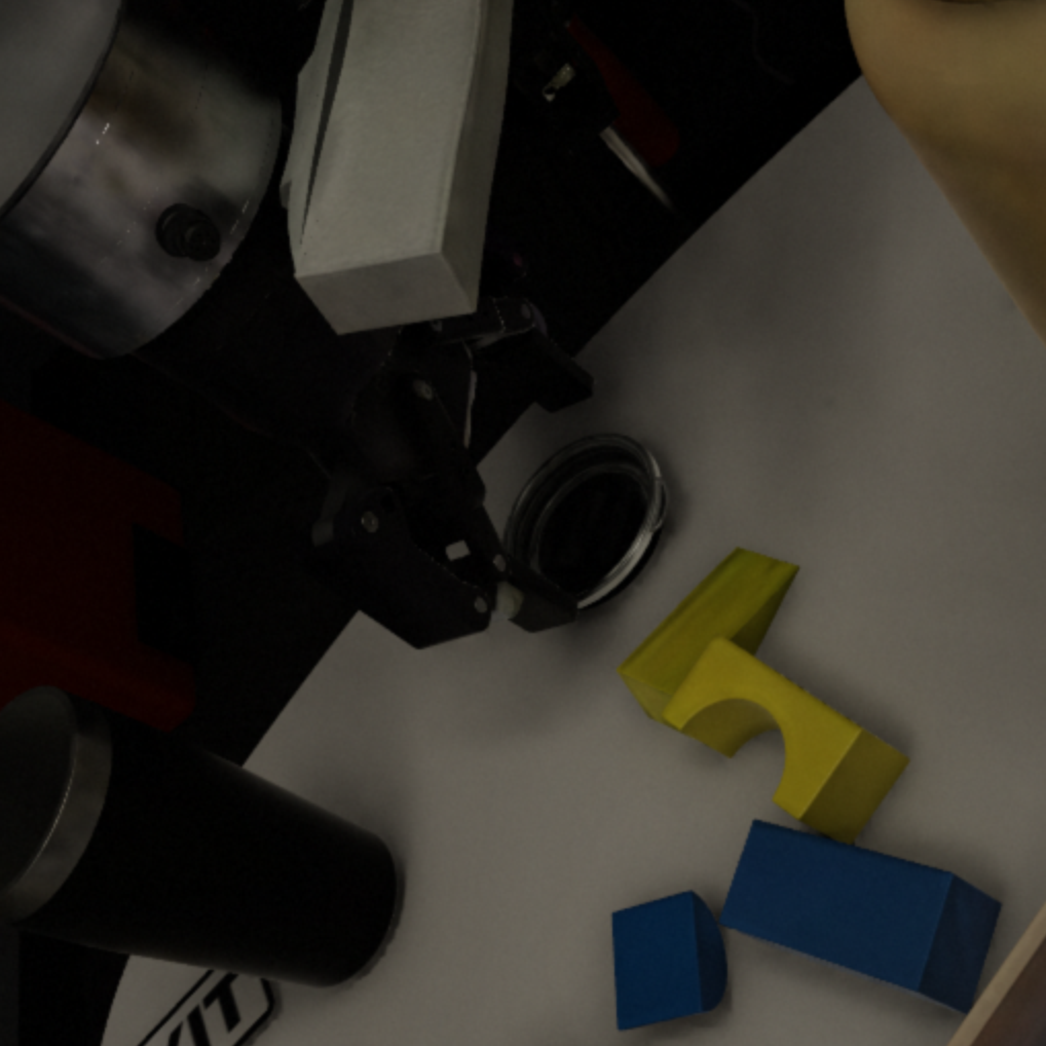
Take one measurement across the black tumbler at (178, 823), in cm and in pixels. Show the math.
Actual size ~ 6.7 cm
Edge pixels: (143, 957), (199, 747)
Size in the image = sqrt((199 - 143)**2 + (957 - 747)**2) = 217 px
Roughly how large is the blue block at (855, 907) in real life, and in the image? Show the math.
Actual size ~ 6.6 cm
Edge pixels: (738, 866), (986, 953)
Size in the image = sqrt((986 - 738)**2 + (953 - 866)**2) = 263 px
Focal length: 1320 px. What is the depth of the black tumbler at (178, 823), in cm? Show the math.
Distance from the camera = focal length * actual size / size in the image = 1320 * 6.7 / 217 = 40.8 cm
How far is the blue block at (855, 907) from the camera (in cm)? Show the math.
Distance from the camera = focal length * actual size / size in the image = 1320 * 6.6 / 263 = 33.1 cm
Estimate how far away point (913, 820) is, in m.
0.36
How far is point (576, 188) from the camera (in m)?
1.88
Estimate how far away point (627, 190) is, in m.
1.80
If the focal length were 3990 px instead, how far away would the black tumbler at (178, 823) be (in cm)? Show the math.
Distance from the camera = focal length * actual size / size in the image = 3990 * 6.7 / 217 = 123.2 cm
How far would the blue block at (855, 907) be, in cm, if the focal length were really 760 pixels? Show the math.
Distance from the camera = focal length * actual size / size in the image = 760 * 6.6 / 263 = 19.1 cm
